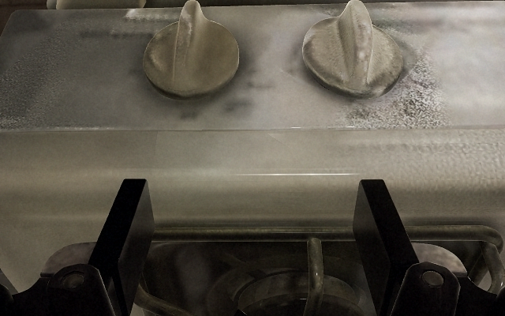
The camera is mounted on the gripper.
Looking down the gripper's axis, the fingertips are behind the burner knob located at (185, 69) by 9 centimeters.
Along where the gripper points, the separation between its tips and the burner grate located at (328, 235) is 7 centimeters.
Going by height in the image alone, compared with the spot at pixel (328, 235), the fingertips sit higher.
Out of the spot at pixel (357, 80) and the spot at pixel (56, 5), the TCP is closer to the spot at pixel (357, 80).
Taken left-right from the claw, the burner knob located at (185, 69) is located 3 centimeters left.
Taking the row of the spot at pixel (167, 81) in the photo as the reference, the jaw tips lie below it.
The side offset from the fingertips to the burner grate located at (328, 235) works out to 4 centimeters right.
